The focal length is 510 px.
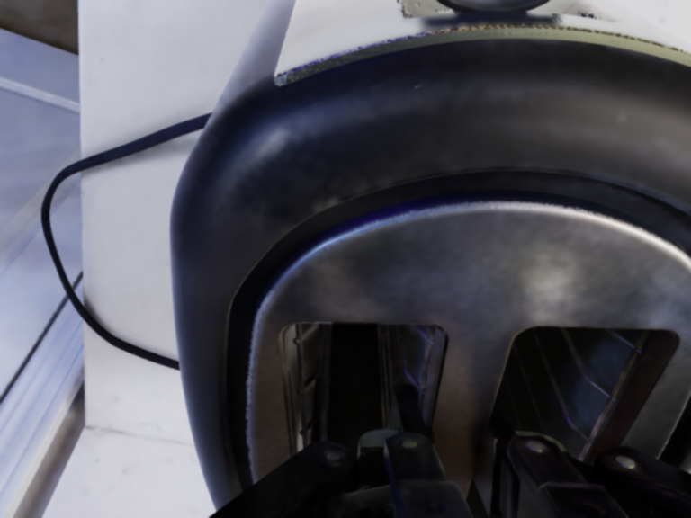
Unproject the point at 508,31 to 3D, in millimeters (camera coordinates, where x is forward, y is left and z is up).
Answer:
(86, -28, 39)

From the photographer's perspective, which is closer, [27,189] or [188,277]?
[188,277]

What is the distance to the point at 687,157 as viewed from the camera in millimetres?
89

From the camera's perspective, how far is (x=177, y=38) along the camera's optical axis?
0.929 ft

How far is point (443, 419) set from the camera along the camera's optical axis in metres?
0.132

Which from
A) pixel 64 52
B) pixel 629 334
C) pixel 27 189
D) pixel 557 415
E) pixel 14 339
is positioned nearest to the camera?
pixel 629 334

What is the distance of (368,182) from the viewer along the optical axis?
0.092 m

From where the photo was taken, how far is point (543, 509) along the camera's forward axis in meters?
0.099

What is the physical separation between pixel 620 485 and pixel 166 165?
304mm

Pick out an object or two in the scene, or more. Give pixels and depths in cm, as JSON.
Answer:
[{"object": "toaster power cord", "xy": [198, 126], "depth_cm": 28.6}]

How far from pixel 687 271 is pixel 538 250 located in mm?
31

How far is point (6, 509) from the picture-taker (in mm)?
438

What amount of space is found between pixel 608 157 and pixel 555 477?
0.066 meters

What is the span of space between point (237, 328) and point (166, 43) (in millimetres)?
228

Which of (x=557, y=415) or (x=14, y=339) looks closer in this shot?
(x=557, y=415)

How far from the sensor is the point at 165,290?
398 mm

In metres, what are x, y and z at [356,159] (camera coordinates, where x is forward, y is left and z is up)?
(0.090, -0.002, 0.018)

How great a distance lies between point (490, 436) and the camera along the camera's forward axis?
132 mm
